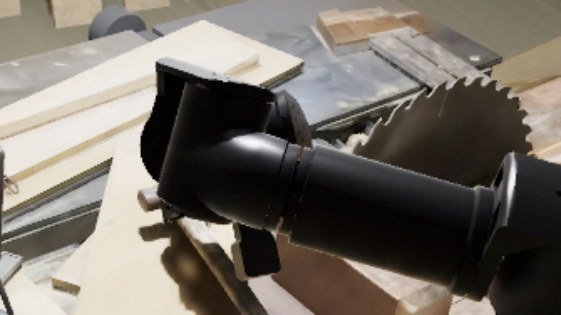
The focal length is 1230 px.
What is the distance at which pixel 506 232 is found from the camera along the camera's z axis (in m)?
0.94

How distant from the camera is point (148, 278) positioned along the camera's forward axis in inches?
61.75

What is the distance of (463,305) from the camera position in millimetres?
1618

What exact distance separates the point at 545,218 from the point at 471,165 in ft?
3.00

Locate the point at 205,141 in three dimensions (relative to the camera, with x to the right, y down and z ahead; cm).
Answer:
(-6.2, -1.3, 101.8)

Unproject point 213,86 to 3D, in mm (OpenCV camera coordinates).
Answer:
(-55, -59, 1018)

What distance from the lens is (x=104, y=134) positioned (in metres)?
1.86

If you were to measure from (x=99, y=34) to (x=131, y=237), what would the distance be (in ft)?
2.44

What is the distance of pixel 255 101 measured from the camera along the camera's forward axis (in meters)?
1.03

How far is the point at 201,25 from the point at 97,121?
387 millimetres

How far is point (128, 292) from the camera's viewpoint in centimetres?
154.2

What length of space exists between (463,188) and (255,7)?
1433 mm

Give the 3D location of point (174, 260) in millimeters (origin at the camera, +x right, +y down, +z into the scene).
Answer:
(-137, 134, 1606)

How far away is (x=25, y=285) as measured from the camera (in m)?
1.56

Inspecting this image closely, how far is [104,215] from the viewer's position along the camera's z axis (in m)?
1.68

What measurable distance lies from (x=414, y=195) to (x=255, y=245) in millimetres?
463

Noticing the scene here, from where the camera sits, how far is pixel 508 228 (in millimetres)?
936
